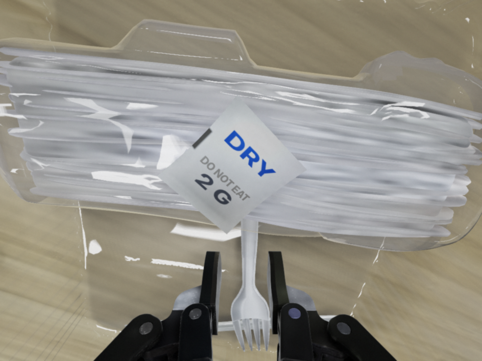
Measured in the wrist cam image, the white fork at (246, 296)'s vertical distance from the end effector's aim line is 4.0 centimetres down.
Using the gripper's own axes, the move from the fingertips to the point at (246, 248) is 0.2 centimetres to the right, 0.2 centimetres up and 1.1 centimetres forward.
The distance separating the point at (250, 335) from the fingertips is 8.1 centimetres.
The gripper's vertical error to the point at (230, 324), expressed in its own frame, is 7.0 centimetres down.
In the left-right direction, the white fork at (246, 296) is displaced from the claw by 0.2 centimetres to the right.
